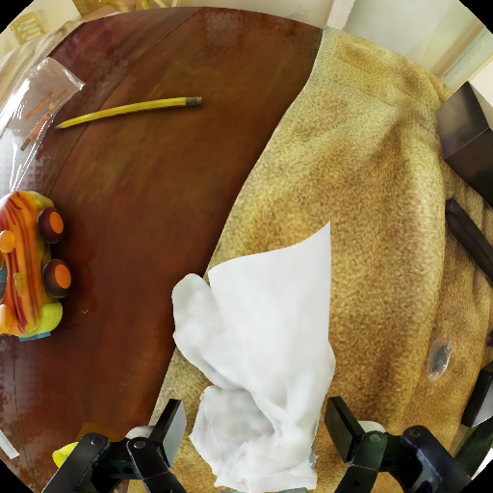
If I'm the end effector, what's the offset to the spot at pixel <396, 251> from my fingertips, in inches?
right: 4.2 in, up: 3.7 in, forward: 0.9 in
For this frame, decide whether the end effector is aligned with the spot at pixel <385, 347> to within 2 in.
no
Given the wrist camera frame, should the end effector be moved up or down to point directly at the yellow pencil?
up
2 in forward along the gripper axis — would that still leave it short of the spot at pixel <142, 81>?
no
